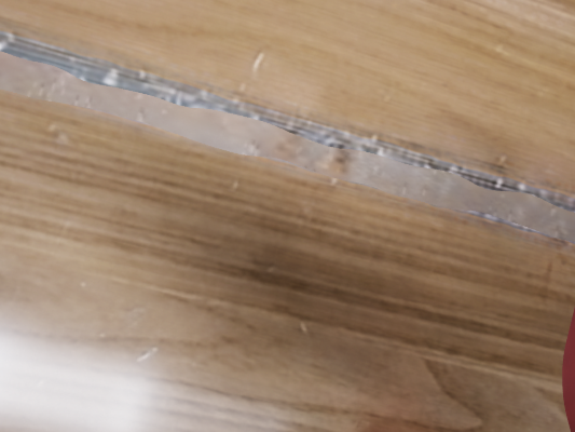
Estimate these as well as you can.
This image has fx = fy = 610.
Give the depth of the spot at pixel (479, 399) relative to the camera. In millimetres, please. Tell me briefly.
Seen from the camera, the spot at pixel (479, 399) lies at a depth of 277 mm.
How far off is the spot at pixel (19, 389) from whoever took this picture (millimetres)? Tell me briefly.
The spot at pixel (19, 389) has a depth from the camera of 248 mm.
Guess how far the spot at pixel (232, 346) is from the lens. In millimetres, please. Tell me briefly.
From the lens, the spot at pixel (232, 346) is about 262 mm away.
